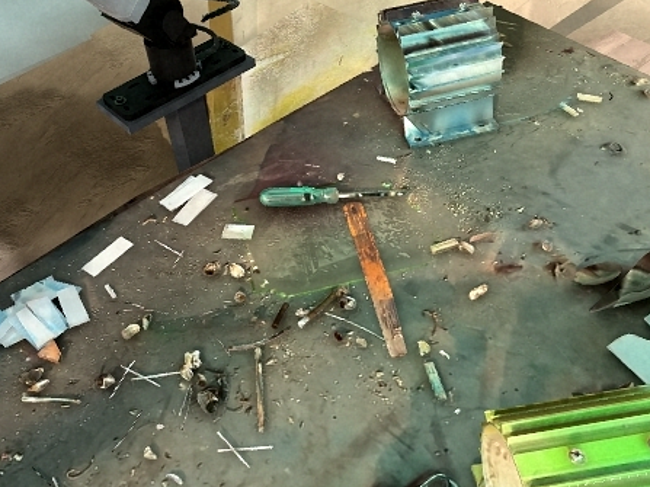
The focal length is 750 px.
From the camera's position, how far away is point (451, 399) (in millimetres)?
659

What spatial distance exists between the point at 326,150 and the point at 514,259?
265mm

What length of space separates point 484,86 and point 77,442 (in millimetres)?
572

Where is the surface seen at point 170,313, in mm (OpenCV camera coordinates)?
(-153, 69, 742)

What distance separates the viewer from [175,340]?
71.9 centimetres

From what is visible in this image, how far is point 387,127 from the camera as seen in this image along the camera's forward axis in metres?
0.920

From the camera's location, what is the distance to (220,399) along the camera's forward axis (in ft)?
2.206

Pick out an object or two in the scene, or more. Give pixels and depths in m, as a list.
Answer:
- finned motor housing (438, 51): 0.827 m
- small dry leaf (598, 274): 0.737 m
- green screwdriver (332, 196): 0.819 m
- rusty orange blade (374, 259): 0.770 m

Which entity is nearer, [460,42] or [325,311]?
[325,311]

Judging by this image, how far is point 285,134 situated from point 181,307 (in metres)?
0.283

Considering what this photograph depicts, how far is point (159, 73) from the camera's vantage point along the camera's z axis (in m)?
0.972

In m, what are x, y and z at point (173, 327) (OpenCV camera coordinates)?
(-0.148, 0.082, 0.729)

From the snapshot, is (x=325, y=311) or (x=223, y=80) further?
(x=223, y=80)

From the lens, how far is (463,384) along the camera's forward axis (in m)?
0.668

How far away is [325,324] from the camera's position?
0.721m

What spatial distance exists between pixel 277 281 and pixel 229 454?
190 mm

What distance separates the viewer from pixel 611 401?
52.5cm

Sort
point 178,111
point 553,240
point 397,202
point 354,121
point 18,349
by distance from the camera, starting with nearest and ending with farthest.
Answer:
point 18,349, point 553,240, point 397,202, point 354,121, point 178,111
